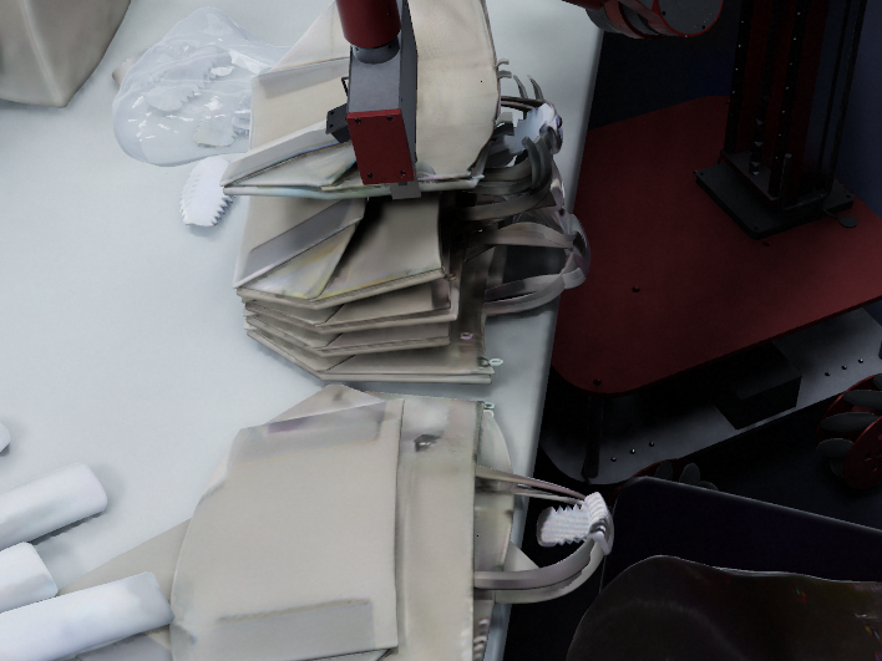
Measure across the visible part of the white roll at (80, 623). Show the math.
Actual span ≈ 4.5 cm
Edge pixels: (71, 593), (88, 648)
Span in pixels = sqrt((88 - 71)^2 + (648 - 593)^2) = 58 px
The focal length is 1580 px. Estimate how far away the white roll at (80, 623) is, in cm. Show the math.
Depth = focal length * actual span / span in pixels = 1580 * 4.5 / 58 = 122.6 cm
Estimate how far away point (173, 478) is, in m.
1.419
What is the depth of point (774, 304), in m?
2.247
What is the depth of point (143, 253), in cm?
164.0
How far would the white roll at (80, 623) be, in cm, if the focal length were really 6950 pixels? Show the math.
Depth = focal length * actual span / span in pixels = 6950 * 4.5 / 58 = 539.2 cm
